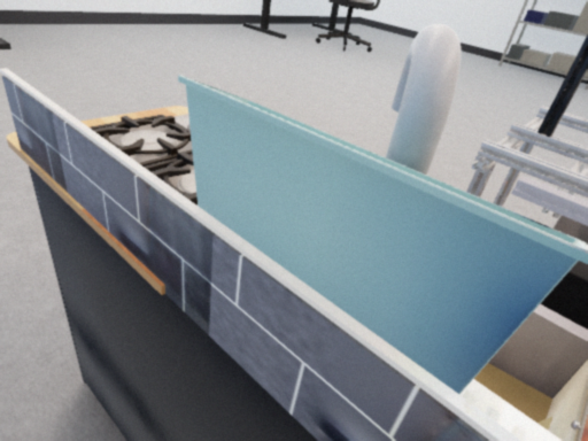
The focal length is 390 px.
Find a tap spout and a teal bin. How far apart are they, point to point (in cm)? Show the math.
Tap spout: pixel (426, 84), depth ≈ 20.7 cm
Teal bin: pixel (310, 193), depth ≈ 20.0 cm
Gap across the image ≈ 8.4 cm
Depth gap = 20.7 - 20.0 = 0.7 cm
Distance = sqrt(gap across the image^2 + depth gap^2) = sqrt(8.4^2 + 0.7^2) = 8.4 cm
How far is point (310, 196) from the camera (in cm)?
20.1
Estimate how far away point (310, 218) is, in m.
0.208
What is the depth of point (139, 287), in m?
0.414
